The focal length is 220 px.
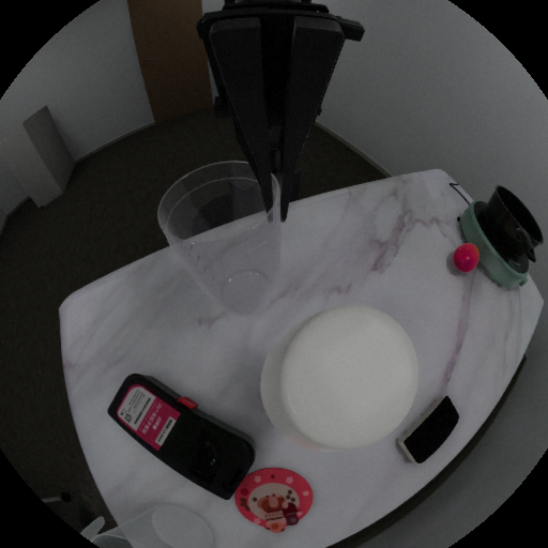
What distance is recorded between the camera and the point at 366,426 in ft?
0.33

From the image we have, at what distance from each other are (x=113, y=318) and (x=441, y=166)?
1.92m

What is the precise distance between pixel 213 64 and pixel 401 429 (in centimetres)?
45.9

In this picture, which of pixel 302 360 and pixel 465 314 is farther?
pixel 465 314

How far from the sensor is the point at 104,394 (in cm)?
26.8

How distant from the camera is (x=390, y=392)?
10.9 cm

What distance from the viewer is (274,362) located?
138 mm

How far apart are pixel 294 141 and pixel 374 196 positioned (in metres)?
0.48

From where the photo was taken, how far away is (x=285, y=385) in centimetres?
11.5

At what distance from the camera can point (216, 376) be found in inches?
11.89

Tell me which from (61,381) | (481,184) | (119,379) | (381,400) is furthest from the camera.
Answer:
(481,184)

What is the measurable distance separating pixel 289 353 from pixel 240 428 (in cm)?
23.0

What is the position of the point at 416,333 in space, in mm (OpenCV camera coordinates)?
(254, 105, 332)

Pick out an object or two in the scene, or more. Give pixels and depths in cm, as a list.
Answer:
- black saucepan (512,218): 29.9 cm
- green electric cooker (495,259): 35.4 cm
- measuring cup (242,244): 12.8 cm
- white bowl (354,400): 10.8 cm
- black case (193,438): 22.4 cm
- red round coaster (263,504): 19.8 cm

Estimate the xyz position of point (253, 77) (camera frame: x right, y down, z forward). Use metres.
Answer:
(-0.010, -0.090, 0.075)

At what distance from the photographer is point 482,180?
0.91m

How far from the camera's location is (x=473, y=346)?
31.0 cm

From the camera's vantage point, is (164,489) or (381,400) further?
(164,489)
